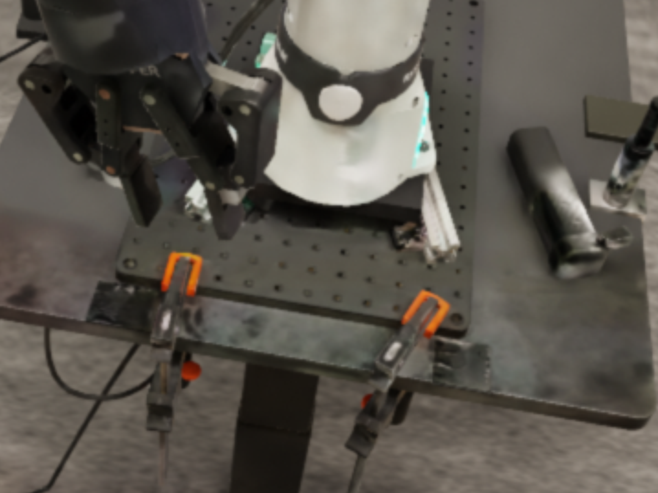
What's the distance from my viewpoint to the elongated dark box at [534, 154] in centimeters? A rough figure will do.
Approx. 105 cm
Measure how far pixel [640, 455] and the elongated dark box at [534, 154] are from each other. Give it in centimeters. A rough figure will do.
Approx. 95 cm
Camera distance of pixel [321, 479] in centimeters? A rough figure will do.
Approx. 174 cm
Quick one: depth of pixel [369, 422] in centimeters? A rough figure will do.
Approx. 93 cm
